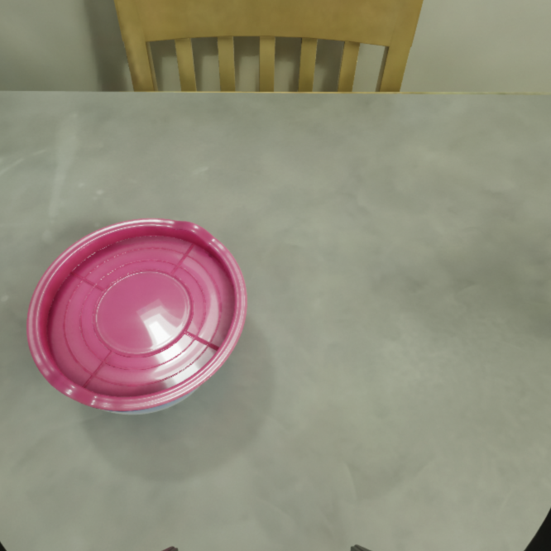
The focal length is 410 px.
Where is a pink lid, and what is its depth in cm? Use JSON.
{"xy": [108, 313], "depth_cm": 34.5}
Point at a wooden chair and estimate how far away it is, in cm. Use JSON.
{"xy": [180, 1], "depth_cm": 55.9}
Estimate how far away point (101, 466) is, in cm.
35.6
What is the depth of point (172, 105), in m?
0.588
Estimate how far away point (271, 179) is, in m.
0.521
